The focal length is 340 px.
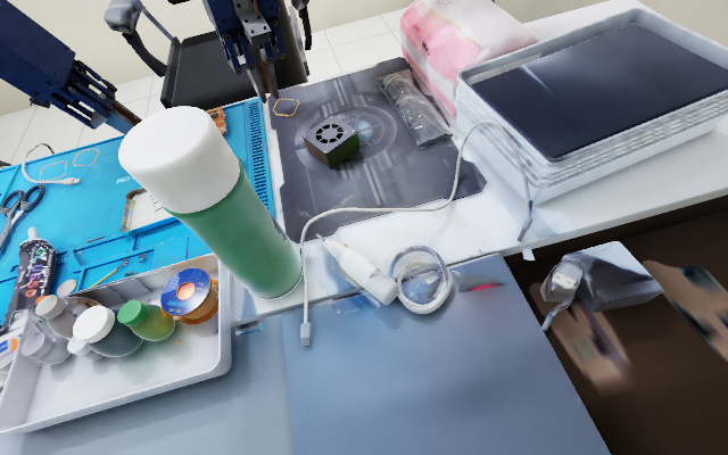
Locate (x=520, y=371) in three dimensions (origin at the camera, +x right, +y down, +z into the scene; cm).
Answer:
(13.8, 12.7, 29.7)

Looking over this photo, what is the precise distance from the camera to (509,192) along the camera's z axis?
1.332 feet

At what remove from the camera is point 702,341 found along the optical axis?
33.6 cm

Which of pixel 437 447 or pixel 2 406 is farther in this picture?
pixel 2 406

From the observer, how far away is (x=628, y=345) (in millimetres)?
343

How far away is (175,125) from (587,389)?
0.421 metres

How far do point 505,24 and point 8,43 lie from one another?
0.573 metres

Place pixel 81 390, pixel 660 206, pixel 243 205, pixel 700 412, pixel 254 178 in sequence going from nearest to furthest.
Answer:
pixel 243 205 < pixel 700 412 < pixel 81 390 < pixel 660 206 < pixel 254 178

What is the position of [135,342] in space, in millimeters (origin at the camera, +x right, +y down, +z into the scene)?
(-234, 119, 347)

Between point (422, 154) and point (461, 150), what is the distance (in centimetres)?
5.6

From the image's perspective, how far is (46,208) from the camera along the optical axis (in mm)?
501

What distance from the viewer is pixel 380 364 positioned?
0.317 m

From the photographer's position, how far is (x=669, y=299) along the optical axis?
36.2 centimetres

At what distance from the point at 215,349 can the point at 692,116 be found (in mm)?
550

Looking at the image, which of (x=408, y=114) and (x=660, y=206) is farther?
(x=408, y=114)

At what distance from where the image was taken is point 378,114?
1.693 ft

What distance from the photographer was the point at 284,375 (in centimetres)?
32.6
